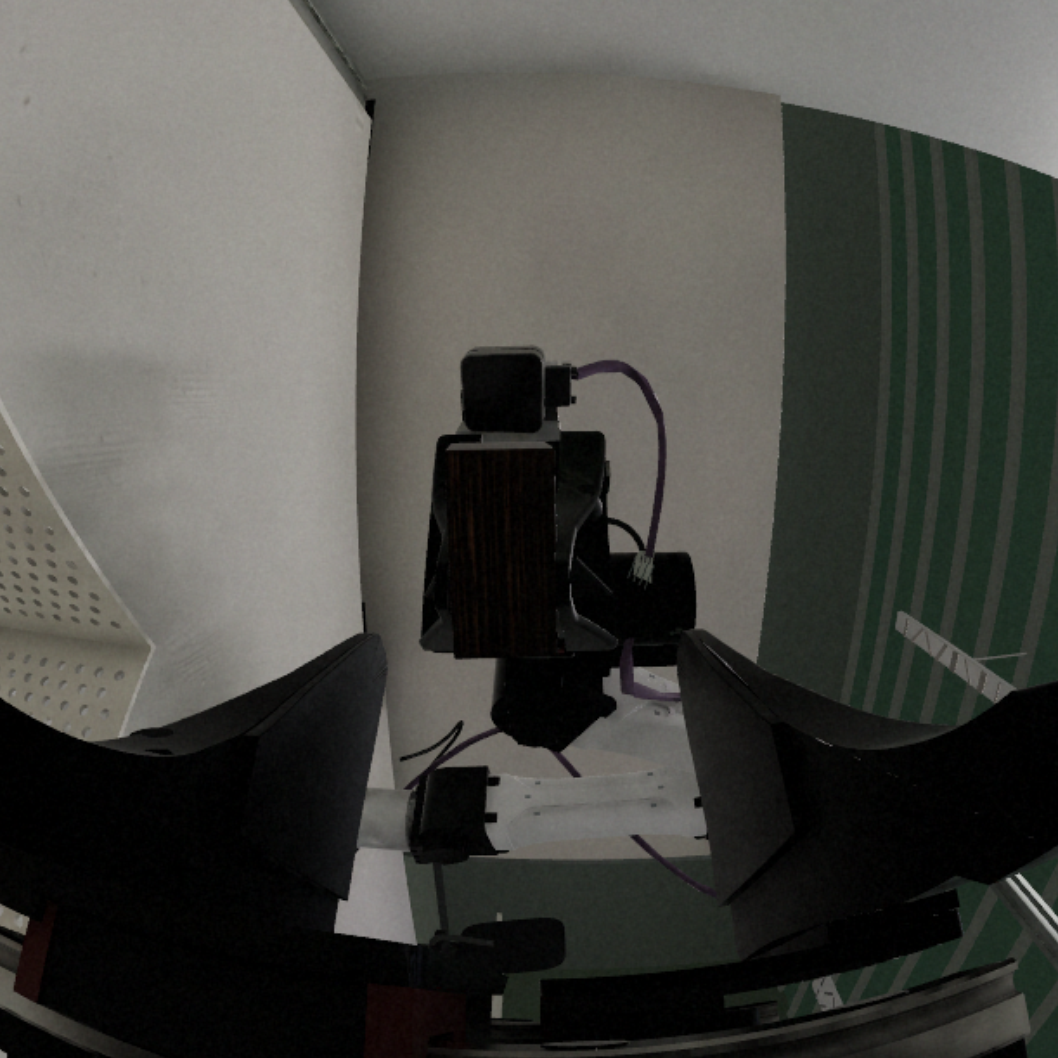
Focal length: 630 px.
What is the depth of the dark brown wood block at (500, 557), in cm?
17.5
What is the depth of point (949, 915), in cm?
6.4
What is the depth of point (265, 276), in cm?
44.3
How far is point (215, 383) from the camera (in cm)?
38.2
